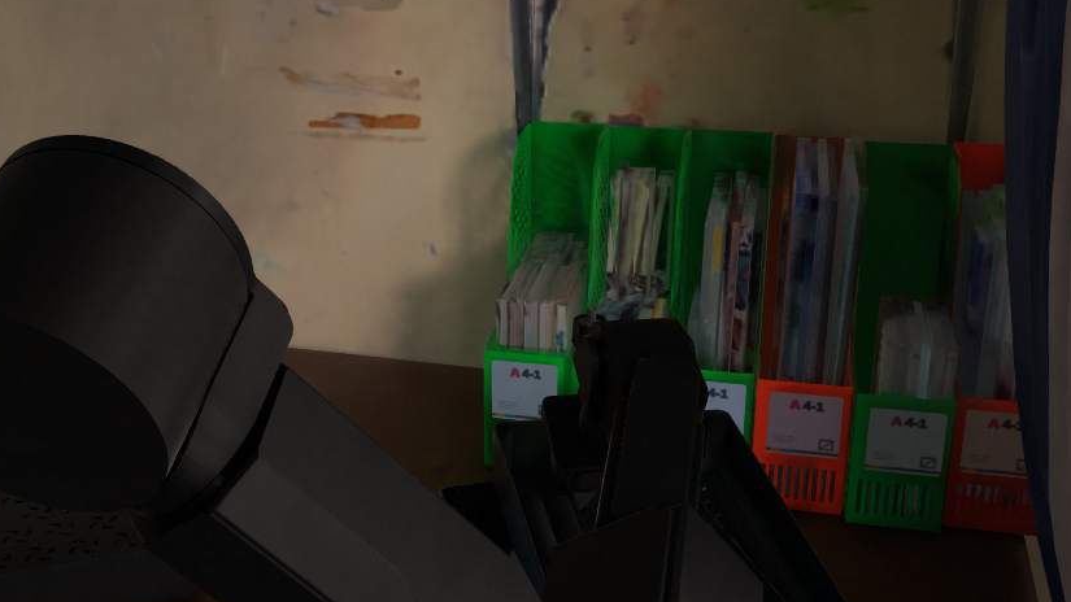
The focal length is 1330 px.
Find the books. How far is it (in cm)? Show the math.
Location: (614, 274)
Edge pixels: (609, 298), (620, 161)
Size in the image = sqrt((620 - 609)^2 + (298 - 161)^2) = 137 px
True size: about 16.5 cm
Distance from the camera = focal length * true size / size in the image = 1330 * 16.5 / 137 = 160.2 cm
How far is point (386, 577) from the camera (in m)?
0.564
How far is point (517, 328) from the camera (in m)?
1.448
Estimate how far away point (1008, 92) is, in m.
0.998
